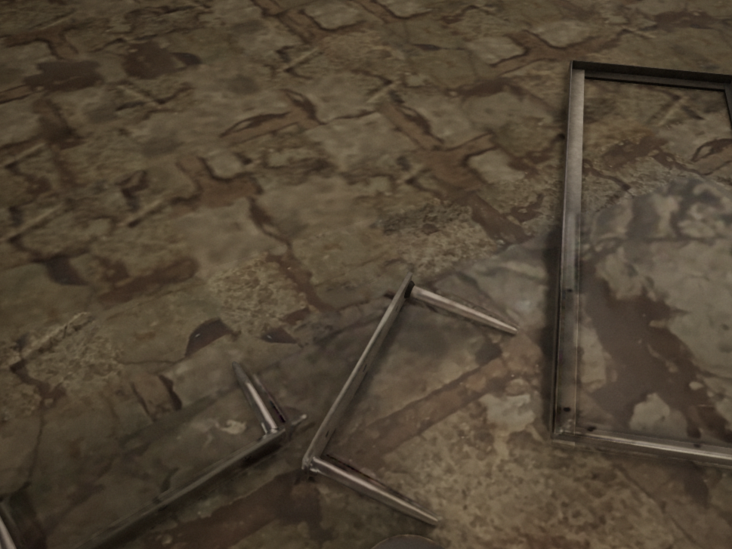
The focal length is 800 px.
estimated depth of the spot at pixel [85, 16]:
172.1 cm
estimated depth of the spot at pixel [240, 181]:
132.4 cm
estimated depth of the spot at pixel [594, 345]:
108.5 cm
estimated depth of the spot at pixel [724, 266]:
120.0 cm
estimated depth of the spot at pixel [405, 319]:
111.3 cm
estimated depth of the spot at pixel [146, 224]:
124.3 cm
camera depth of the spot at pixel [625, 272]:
118.6 cm
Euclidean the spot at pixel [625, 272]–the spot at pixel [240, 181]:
62.8 cm
